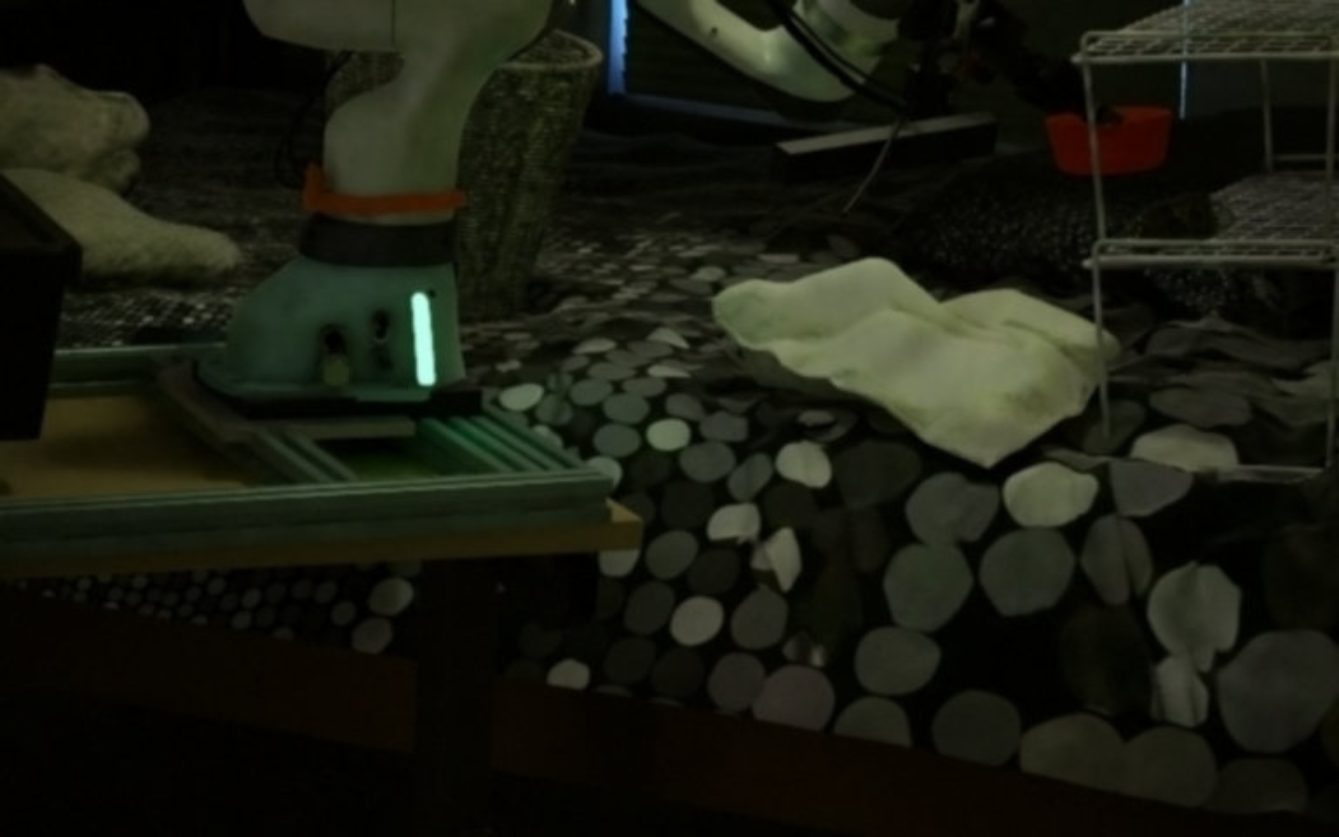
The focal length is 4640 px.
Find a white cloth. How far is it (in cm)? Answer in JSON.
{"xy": [921, 356], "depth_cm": 414.1}
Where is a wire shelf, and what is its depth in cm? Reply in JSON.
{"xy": [1280, 18], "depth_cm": 424.9}
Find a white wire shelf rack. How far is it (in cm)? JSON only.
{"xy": [1233, 196], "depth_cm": 449.5}
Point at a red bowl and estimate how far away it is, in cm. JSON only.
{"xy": [1128, 156], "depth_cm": 434.6}
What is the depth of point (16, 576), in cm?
353.2
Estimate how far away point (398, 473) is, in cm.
382.5
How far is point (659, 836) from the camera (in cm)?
544.6
